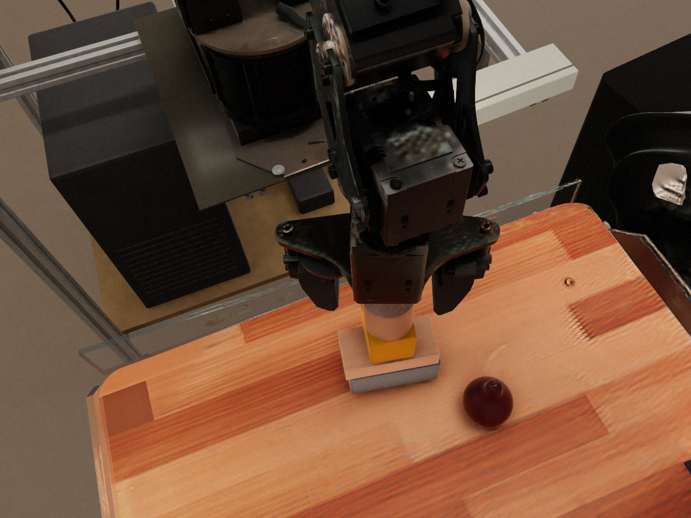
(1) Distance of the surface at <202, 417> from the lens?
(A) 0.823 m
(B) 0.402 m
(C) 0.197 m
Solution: B
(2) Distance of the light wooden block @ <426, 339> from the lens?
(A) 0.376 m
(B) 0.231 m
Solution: A
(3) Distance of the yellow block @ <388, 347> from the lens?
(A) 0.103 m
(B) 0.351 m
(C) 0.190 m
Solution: B
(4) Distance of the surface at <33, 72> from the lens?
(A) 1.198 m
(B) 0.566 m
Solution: B
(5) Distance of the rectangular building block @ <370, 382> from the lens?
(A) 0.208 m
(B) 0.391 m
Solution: B
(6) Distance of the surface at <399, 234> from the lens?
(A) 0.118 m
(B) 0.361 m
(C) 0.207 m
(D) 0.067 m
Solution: C
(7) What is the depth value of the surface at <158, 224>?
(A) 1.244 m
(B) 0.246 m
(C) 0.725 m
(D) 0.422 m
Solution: C
